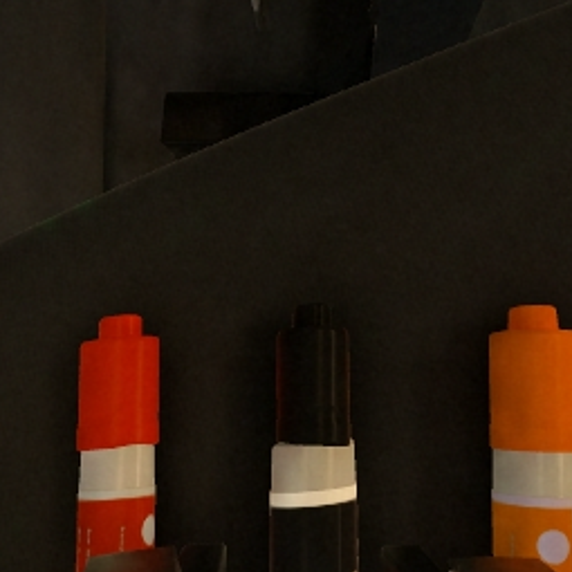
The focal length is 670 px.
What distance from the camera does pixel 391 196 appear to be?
0.163 metres

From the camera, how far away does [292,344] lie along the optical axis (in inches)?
5.53

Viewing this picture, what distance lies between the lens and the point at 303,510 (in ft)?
0.445

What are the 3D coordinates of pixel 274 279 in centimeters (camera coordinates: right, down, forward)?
(-0.3, -0.2, 16.0)

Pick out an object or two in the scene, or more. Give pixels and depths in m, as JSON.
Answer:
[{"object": "black marker", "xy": [306, 499], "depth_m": 0.136}]

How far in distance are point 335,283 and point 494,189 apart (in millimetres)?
44

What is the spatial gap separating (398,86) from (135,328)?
9.5cm

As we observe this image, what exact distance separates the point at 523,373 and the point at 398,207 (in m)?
0.049

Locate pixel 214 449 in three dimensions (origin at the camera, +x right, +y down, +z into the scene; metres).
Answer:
(-0.017, 0.038, 0.154)

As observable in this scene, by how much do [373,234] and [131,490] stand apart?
0.263ft

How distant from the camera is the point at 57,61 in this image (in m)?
0.788

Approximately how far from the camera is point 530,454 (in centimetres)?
13.3

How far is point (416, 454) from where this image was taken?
0.498 feet

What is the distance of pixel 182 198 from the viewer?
175 millimetres

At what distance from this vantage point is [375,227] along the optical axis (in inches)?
6.33
